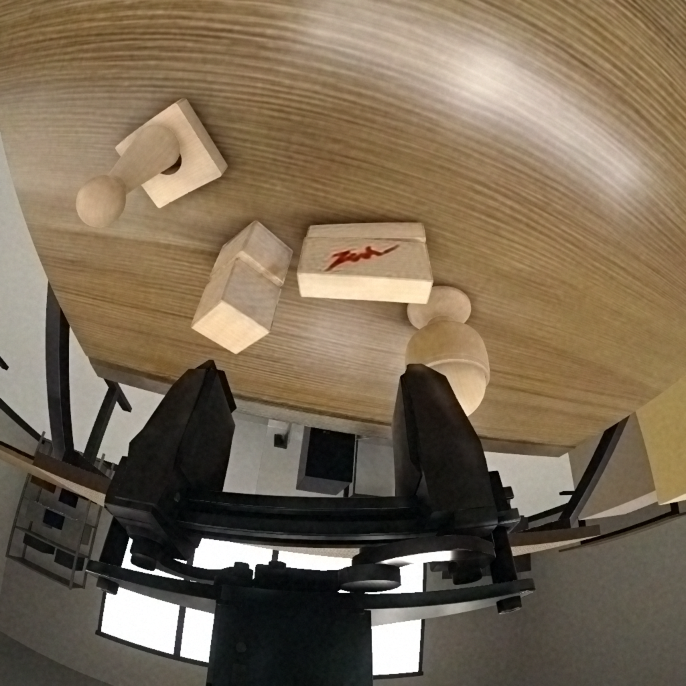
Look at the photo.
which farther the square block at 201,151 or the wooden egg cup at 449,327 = the wooden egg cup
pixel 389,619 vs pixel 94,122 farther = pixel 94,122
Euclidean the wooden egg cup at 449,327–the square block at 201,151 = 154 mm
